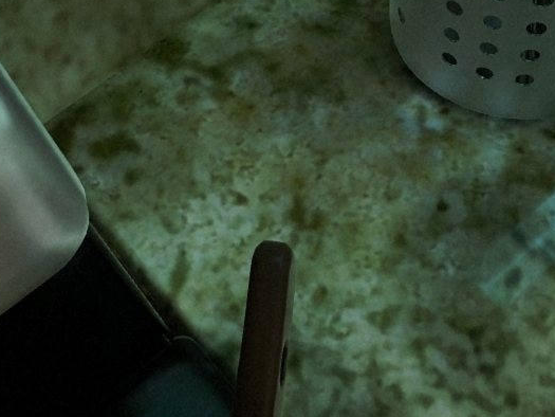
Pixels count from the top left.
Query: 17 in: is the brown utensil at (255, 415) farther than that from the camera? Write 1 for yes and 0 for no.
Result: 0
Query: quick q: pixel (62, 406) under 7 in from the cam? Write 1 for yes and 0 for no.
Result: 0
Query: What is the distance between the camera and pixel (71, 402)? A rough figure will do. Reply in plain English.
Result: The depth is 11 in.
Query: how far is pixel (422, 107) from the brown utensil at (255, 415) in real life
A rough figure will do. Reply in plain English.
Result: Roughly 8 in in a straight line.
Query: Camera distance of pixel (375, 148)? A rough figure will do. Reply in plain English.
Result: 14 in.
